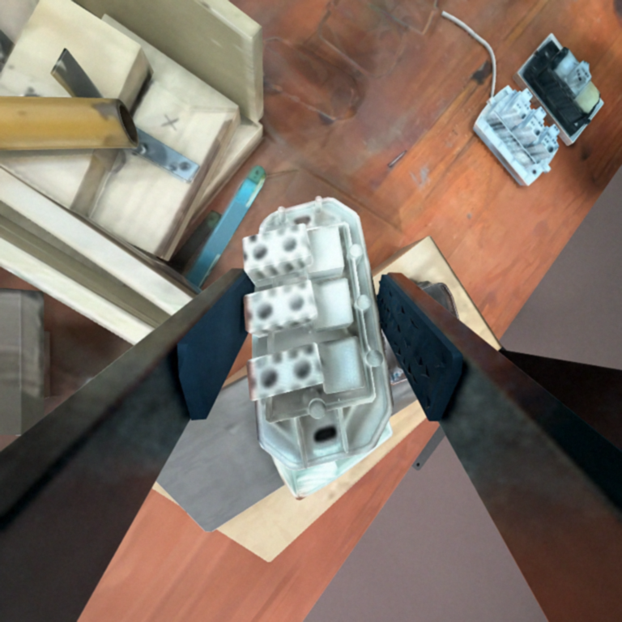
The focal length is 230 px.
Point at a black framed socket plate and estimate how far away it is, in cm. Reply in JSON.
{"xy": [567, 98], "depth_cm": 30.0}
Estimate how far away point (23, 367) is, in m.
0.153
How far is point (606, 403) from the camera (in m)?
0.324
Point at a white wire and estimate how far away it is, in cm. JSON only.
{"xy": [493, 62], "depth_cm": 29.8}
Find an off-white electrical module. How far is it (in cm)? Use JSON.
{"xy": [338, 416], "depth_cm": 8.5}
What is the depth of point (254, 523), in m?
0.204
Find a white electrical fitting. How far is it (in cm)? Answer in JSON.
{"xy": [504, 111], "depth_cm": 27.5}
